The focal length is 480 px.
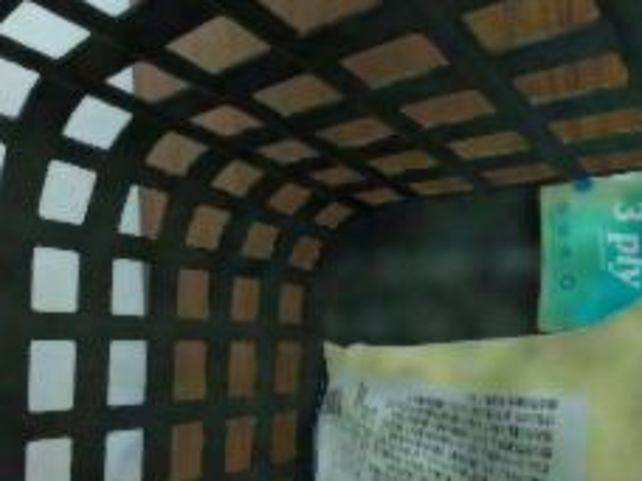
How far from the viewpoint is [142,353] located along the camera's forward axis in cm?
48.7

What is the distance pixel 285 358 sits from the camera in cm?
34.0

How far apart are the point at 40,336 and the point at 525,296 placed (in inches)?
6.87

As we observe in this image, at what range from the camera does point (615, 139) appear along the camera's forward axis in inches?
5.08

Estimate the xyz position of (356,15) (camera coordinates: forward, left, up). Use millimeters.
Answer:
(115, -11, 45)

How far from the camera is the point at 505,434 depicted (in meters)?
0.090

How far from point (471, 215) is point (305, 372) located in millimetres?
118

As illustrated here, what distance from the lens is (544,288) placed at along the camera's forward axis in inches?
5.95

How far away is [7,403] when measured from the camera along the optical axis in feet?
0.634

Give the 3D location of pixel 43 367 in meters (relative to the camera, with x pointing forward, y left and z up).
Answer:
(0.442, 0.194, -0.107)

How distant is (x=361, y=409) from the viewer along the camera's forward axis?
17.2 centimetres

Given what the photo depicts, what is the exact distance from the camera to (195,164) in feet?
0.686

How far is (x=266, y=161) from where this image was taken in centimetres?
20.5

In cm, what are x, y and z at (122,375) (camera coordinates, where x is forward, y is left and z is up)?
(47.2, 15.4, -12.5)
